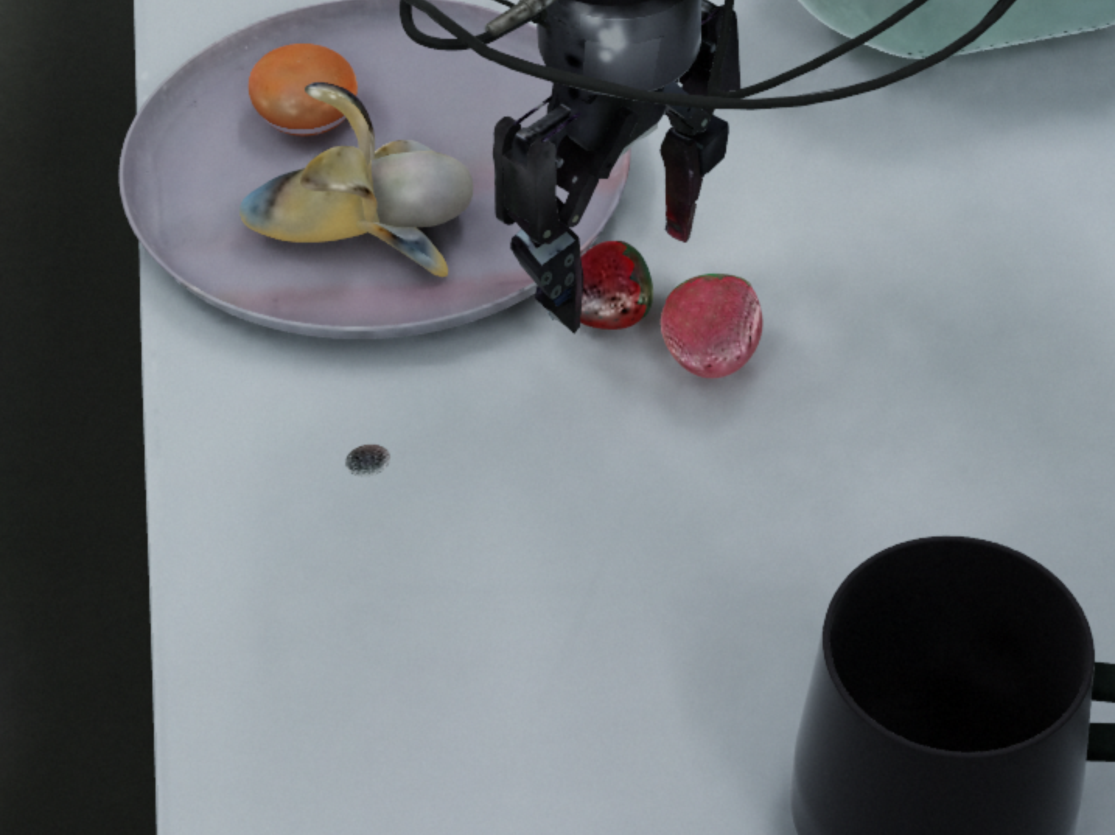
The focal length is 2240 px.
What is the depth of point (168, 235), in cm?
117.4
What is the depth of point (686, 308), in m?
1.104
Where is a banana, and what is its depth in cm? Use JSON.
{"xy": [346, 190], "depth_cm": 111.8}
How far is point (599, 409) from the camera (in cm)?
111.2
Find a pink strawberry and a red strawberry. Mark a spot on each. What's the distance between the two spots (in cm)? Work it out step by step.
Pink strawberry: pixel (703, 321), depth ~ 109.8 cm
Red strawberry: pixel (621, 269), depth ~ 112.4 cm
Difference across the image ~ 5.0 cm
Depth difference = 112.4 - 109.8 = 2.6 cm
Distance = sqrt(difference across the image**2 + depth difference**2) = sqrt(5.0**2 + 2.6**2) = 5.6 cm
